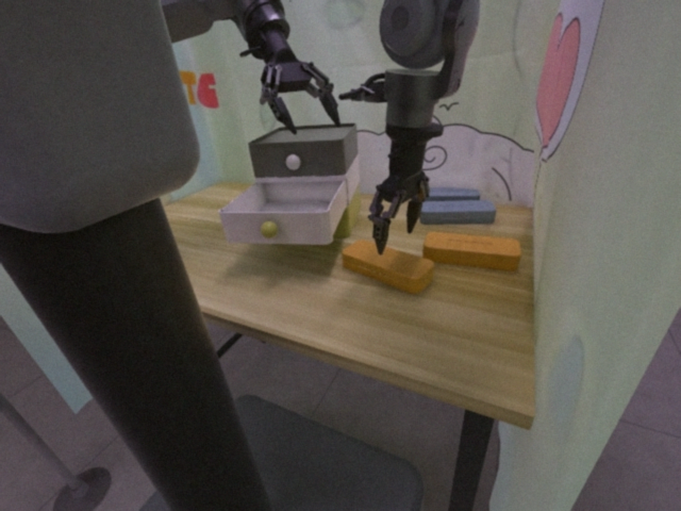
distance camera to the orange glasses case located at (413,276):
20.8 in
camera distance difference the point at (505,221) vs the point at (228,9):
7.7 in
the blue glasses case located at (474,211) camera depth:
28.8 in
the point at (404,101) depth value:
16.0 in
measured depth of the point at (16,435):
47.5 in
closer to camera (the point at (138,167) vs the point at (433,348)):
the point at (138,167)
